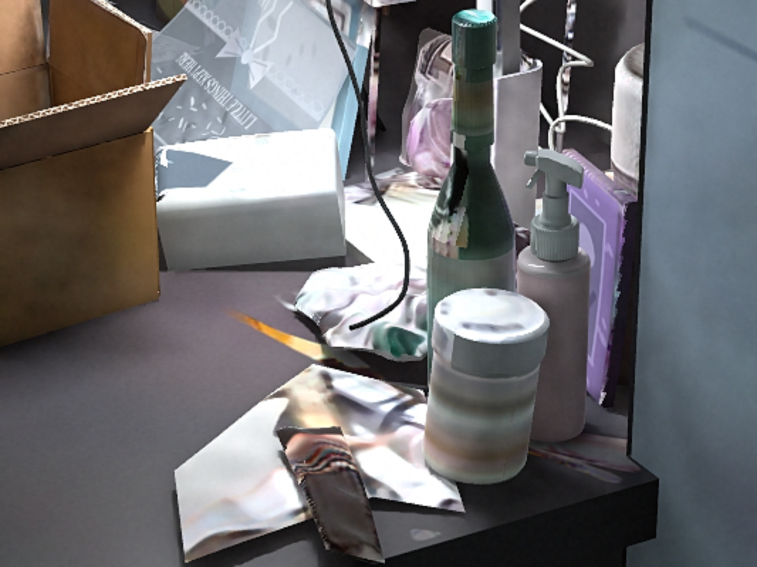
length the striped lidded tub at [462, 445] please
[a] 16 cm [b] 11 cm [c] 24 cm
[b]
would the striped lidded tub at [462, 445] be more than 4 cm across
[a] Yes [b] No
[a]
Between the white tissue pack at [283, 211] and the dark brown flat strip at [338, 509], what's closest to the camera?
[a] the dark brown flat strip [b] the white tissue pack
[a]
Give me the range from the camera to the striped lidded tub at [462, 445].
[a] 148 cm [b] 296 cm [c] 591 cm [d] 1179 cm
[a]
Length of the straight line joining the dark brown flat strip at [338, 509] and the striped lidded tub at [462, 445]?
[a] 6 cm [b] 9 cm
[b]
